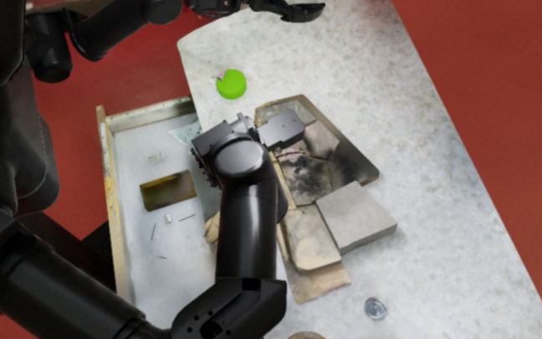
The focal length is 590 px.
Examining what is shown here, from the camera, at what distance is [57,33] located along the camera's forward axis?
45.60 inches

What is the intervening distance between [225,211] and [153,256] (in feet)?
2.127

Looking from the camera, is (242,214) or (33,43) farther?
(33,43)

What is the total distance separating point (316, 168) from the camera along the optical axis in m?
1.105

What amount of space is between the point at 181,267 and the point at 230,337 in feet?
2.484

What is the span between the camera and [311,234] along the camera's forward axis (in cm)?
106.8

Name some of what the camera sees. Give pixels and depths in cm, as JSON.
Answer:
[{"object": "small grey disc", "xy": [379, 309], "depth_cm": 102.8}, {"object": "grey block", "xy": [351, 224], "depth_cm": 104.4}]

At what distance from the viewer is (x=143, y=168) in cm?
143.8

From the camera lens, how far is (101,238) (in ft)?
6.202

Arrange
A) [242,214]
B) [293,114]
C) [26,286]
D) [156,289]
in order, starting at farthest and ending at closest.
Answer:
[156,289]
[293,114]
[242,214]
[26,286]

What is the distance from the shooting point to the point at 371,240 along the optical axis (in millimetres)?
1069

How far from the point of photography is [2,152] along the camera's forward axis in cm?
72.4

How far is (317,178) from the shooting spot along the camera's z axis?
3.599ft

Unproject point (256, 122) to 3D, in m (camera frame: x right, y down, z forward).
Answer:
(-0.029, -0.093, 1.173)

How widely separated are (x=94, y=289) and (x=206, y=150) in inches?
10.67

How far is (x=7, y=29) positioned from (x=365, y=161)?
2.189 ft

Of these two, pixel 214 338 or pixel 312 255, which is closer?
pixel 214 338

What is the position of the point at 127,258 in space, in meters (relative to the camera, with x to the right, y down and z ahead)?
(-0.324, 0.200, 1.336)
